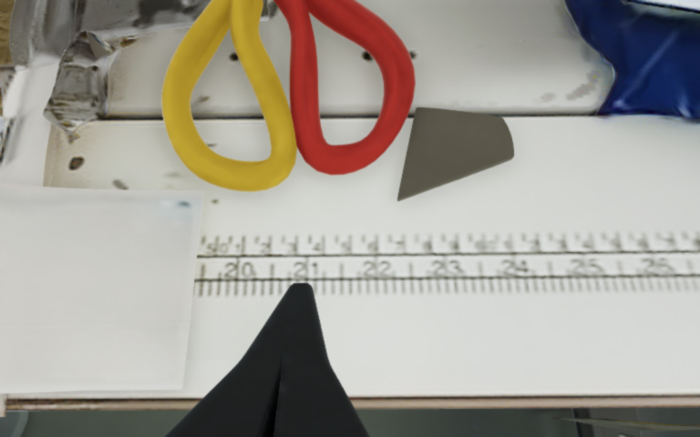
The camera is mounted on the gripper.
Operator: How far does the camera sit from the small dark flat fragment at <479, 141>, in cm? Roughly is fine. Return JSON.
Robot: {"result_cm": 20}
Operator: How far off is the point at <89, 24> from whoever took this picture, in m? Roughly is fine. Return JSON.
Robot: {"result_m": 0.22}
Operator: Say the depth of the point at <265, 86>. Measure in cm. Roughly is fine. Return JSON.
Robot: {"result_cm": 20}
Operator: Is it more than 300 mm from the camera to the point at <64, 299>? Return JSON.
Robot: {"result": false}
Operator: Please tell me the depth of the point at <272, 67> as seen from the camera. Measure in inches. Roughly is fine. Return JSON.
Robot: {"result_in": 8}
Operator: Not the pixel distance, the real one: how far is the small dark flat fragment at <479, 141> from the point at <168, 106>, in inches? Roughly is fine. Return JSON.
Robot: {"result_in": 5}
